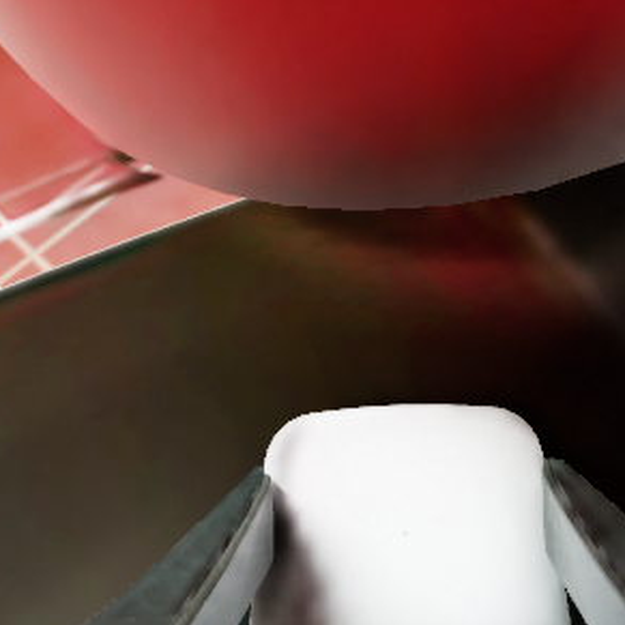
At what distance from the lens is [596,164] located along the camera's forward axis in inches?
2.47

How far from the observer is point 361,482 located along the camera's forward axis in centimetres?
9.1

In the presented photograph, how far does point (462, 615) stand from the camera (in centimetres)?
8.2

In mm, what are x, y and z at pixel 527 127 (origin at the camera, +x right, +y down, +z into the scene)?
(21, -18, 51)

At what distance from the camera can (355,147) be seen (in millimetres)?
59

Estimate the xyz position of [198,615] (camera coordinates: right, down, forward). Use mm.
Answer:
(-10, 27, 63)

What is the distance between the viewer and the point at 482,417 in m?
0.092

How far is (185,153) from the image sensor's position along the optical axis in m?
0.081

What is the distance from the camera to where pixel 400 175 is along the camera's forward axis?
0.062 m

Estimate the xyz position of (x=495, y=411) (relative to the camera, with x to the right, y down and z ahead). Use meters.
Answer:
(0.030, 0.015, 0.092)

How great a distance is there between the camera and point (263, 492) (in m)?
0.088

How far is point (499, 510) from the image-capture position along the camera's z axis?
8.6 cm

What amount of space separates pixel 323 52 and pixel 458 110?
13mm

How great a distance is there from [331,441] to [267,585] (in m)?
0.020
